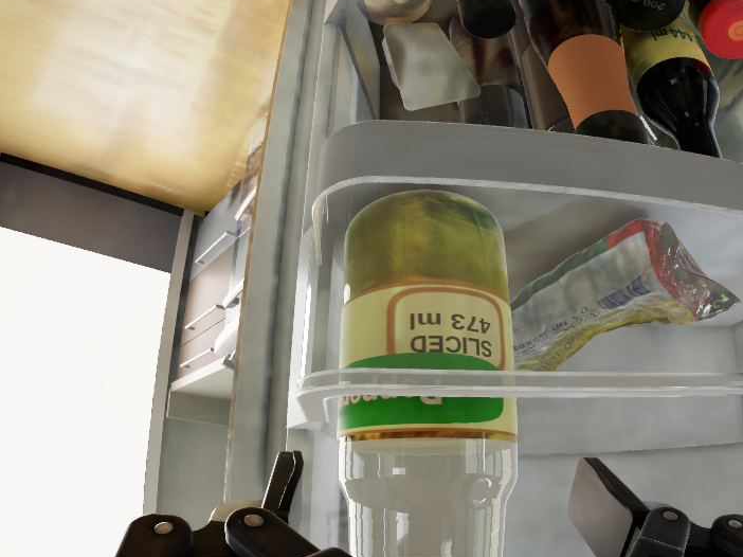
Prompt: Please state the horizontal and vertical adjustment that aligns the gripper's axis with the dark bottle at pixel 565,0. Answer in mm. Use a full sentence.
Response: To center the dark bottle at pixel 565,0 on the tool axis, the gripper moves 93 mm right and 213 mm up.

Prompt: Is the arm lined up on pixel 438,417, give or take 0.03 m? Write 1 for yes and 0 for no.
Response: 1

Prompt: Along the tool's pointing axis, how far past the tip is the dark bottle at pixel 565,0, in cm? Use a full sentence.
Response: The remaining forward travel before the fingers are even with the dark bottle at pixel 565,0 is 10.8 cm.

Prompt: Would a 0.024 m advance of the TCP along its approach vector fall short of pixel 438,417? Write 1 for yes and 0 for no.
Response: 0

